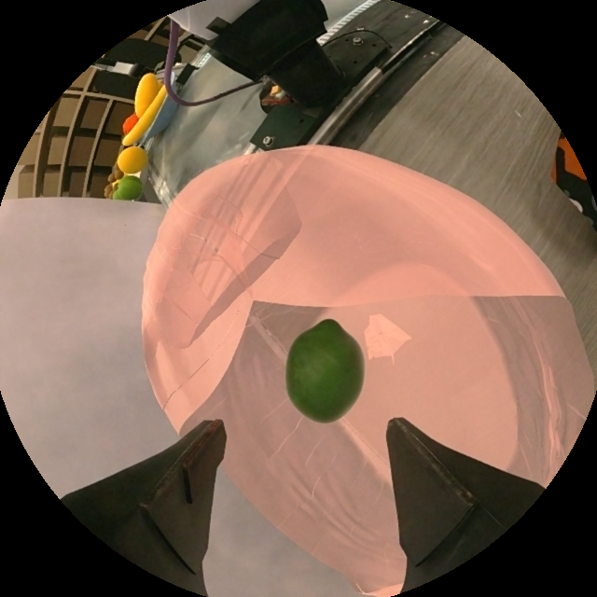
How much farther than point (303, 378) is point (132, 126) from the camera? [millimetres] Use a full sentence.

The depth of point (132, 126) minus the depth of point (303, 378) comes out to 193 millimeters.

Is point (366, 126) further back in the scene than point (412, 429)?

yes

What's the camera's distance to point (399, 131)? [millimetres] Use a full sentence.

Relative to the camera, point (399, 131) sits at a depth of 136 millimeters.

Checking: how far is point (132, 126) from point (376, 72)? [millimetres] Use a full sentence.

The segment joining point (132, 126) and point (376, 72) has a length of 641 millimeters.

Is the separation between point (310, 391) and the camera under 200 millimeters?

yes

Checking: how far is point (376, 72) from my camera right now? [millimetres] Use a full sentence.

From where the picture was taken, point (376, 72) is about 124 millimeters away.

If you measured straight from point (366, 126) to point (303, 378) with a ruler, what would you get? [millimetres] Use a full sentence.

As the crow flies, point (366, 126) to point (303, 378) is 237 millimeters.

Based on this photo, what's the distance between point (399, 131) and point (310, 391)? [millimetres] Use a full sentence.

The distance separating point (399, 131) and point (310, 391) is roughly 228 millimeters.

